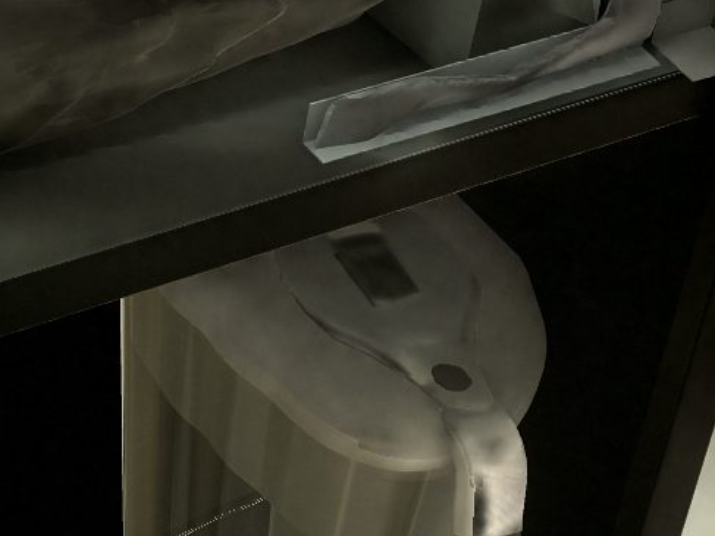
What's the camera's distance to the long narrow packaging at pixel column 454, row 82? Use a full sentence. Along the camera's viewing axis, the long narrow packaging at pixel column 454, row 82 is 43.1 in out.
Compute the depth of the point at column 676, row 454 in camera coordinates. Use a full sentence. Looking through the camera, the point at column 676, row 454 is about 50.4 in away.
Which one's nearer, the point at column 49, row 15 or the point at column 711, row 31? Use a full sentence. Of the two, the point at column 49, row 15 and the point at column 711, row 31, the one nearest the camera is the point at column 49, row 15.
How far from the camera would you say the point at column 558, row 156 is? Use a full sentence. The estimated depth of the point at column 558, row 156 from the camera is 44.8 in.
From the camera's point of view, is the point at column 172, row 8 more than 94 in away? no
